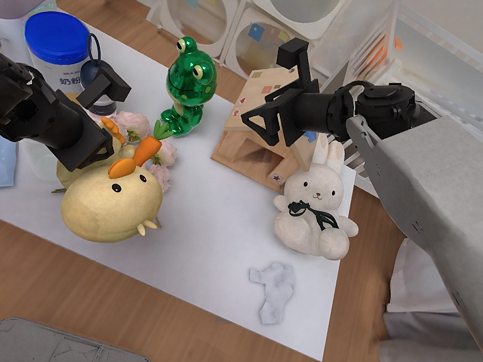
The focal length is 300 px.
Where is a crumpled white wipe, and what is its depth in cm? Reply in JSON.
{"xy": [276, 286], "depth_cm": 75.8}
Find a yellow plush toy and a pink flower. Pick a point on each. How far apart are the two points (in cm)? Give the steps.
Yellow plush toy: at (114, 212), depth ≈ 42.6 cm
Pink flower: at (129, 119), depth ≈ 73.2 cm
Difference in the image plane ≈ 21.5 cm
Depth difference = 73.2 − 42.6 = 30.6 cm
Straight-line distance = √(difference in the image plane² + depth difference²) = √(21.5² + 30.6²) = 37.4 cm
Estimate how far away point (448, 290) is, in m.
0.30
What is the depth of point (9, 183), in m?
0.65
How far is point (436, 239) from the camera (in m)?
0.30
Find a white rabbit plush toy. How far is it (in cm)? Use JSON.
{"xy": [309, 194], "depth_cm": 76.9}
